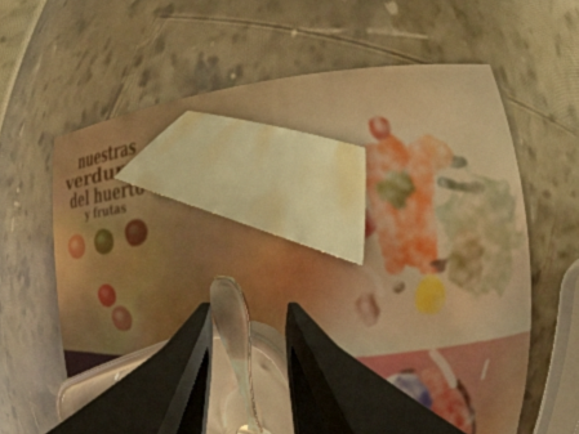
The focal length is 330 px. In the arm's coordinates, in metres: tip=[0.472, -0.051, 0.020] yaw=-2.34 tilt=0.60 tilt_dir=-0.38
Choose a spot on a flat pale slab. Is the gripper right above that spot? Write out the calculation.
Flat pale slab: pixel (268, 179)
Spot straight below the gripper: (276, 293)
Gap right in the image ≈ -0.003 m
Gap up in the image ≈ 0.057 m
Image right, in the arm's axes = (cos(yaw), sin(yaw)) = (cos(-2.34), sin(-2.34)) = (-0.696, -0.718)
Image up, in the arm's axes = (-sin(yaw), cos(yaw)) = (0.718, -0.696)
Move = gap right × image right + gap up × image up = -0.003 × (-0.696, -0.718) + 0.057 × (0.718, -0.696) = (0.043, -0.038) m
Goal = tip + move = (0.472, -0.051) + (0.043, -0.038) = (0.515, -0.089) m
Distance to move = √(0.043² + (-0.038)²) = 0.057 m
Lined up (within 0.02 m)? 0.057 ≥ 0.02, so no
